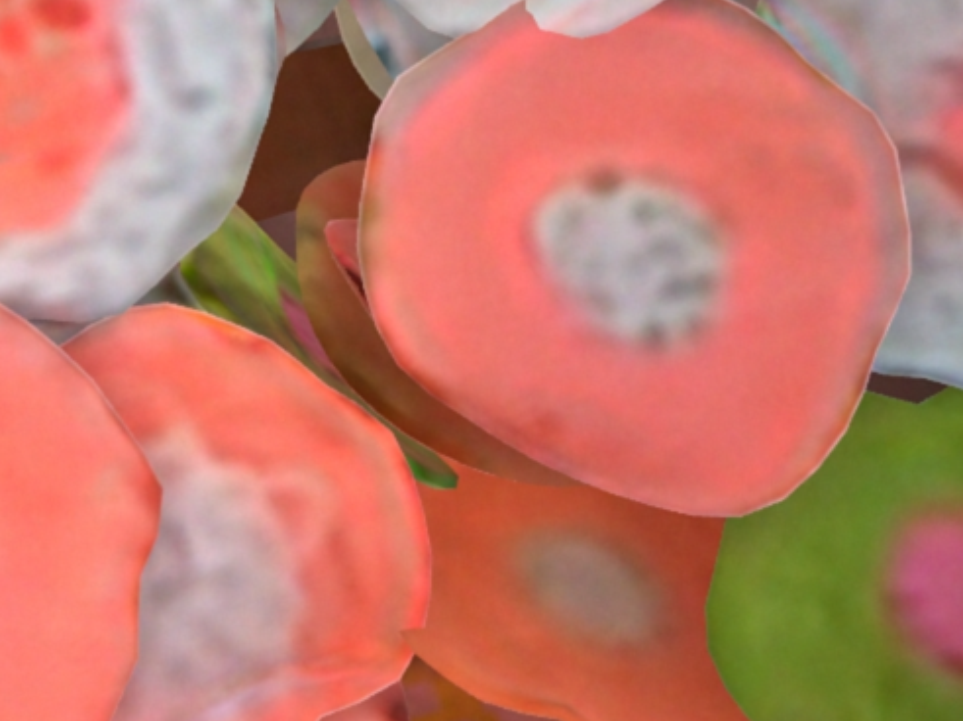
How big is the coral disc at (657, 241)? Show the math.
Real size ≈ 7.1 cm
Opposite edges: (380, 103), (876, 351)
Size in the image = sqrt((876 - 380)^2 + (351 - 103)^2) = 555 px
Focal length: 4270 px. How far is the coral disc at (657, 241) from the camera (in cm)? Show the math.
Depth = focal length * real size / size in the image = 4270 * 7.1 / 555 = 54.6 cm
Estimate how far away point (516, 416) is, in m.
0.54
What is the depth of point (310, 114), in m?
0.64
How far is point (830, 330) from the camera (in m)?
0.54
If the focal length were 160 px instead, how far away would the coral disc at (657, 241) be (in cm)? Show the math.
Depth = focal length * real size / size in the image = 160 * 7.1 / 555 = 2.0 cm
